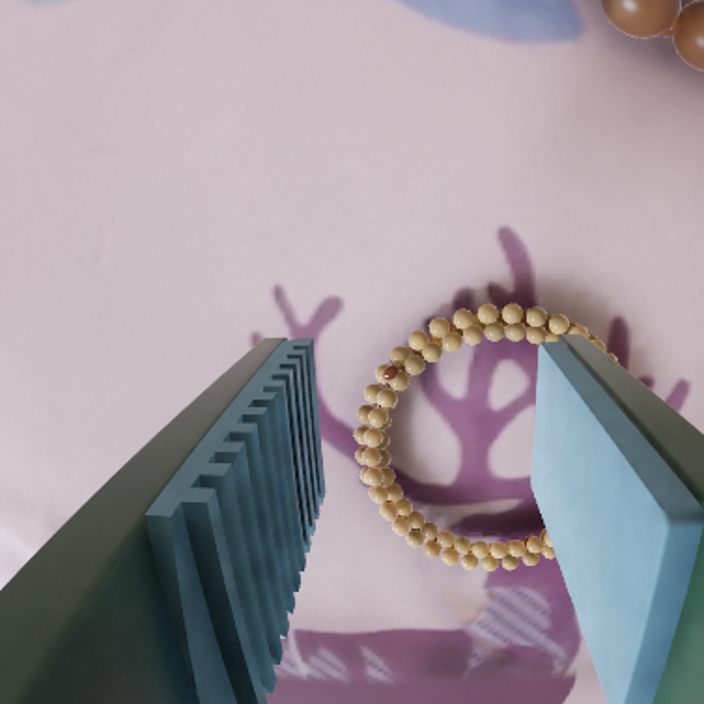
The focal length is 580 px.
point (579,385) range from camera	6 cm.
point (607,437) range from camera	5 cm.
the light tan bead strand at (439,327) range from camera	12 cm.
